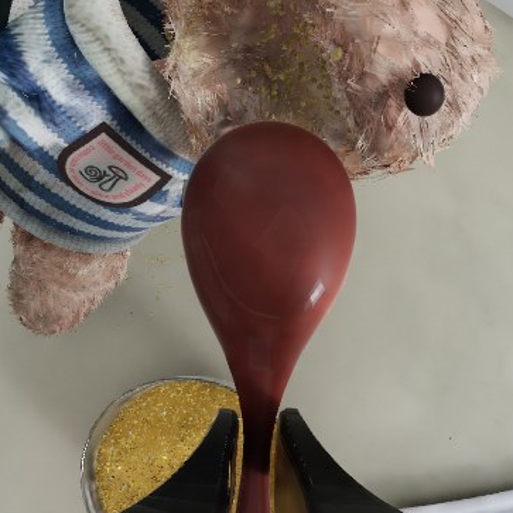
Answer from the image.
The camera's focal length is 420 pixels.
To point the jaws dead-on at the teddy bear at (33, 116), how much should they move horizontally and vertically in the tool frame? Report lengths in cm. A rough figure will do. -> Correction is 7 cm to the left and 10 cm up.
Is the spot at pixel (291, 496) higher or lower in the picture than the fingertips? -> The spot at pixel (291, 496) is lower in the picture.
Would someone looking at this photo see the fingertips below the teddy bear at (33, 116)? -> Yes.
